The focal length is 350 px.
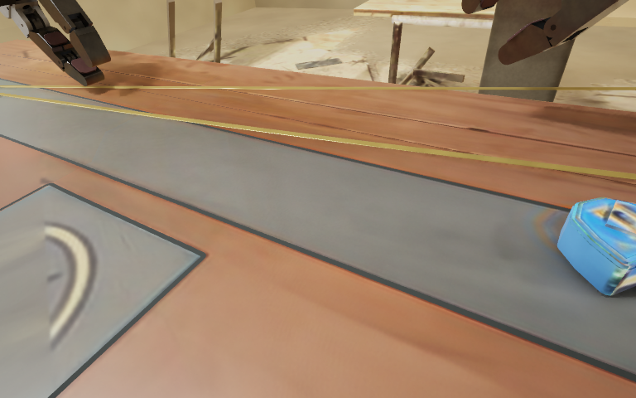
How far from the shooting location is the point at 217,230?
30.2 cm

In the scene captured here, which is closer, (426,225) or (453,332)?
(453,332)

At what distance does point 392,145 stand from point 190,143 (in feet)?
0.801

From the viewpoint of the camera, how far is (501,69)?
2.018 feet

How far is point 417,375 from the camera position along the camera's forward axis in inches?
7.62

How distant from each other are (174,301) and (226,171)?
164 millimetres

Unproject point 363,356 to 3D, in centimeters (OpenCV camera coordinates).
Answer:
(2.6, 9.2, 20.4)

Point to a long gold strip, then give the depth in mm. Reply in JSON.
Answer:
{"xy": [428, 150], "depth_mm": 372}

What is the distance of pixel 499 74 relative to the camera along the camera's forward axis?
24.44 inches

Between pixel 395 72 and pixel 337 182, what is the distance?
206.2 centimetres

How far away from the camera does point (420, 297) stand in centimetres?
23.3

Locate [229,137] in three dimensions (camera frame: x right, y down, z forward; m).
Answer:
(-0.110, -0.077, 0.437)

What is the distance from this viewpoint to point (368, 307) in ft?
0.754

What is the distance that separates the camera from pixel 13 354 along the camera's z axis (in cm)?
22.4

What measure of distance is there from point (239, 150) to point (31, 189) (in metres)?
0.225

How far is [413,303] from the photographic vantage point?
0.229 meters

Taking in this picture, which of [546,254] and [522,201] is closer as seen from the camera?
[546,254]

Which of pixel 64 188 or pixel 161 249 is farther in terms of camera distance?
pixel 64 188
